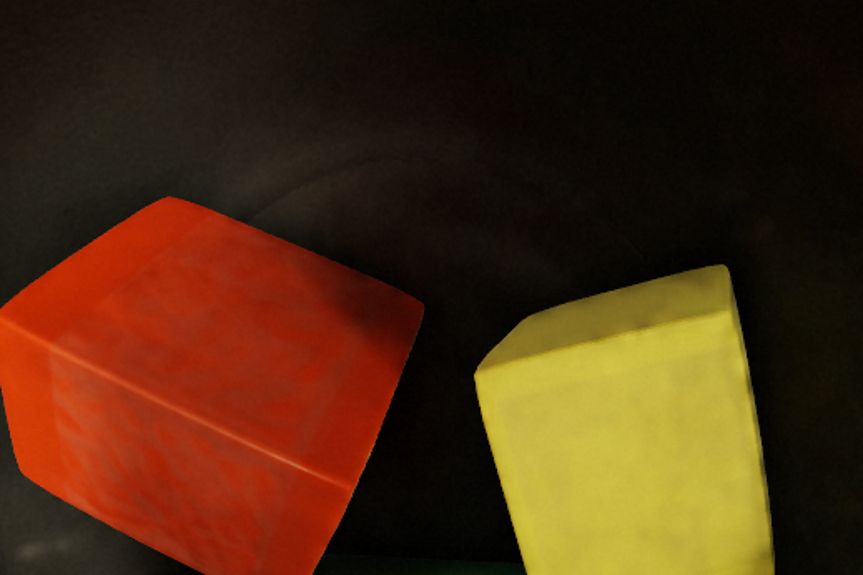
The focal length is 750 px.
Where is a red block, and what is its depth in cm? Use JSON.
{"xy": [153, 371], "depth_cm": 6.6}
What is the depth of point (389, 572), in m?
0.104
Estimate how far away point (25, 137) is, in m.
0.082
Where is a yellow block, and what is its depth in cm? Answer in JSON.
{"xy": [650, 492], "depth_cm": 7.6}
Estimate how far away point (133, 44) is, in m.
0.081
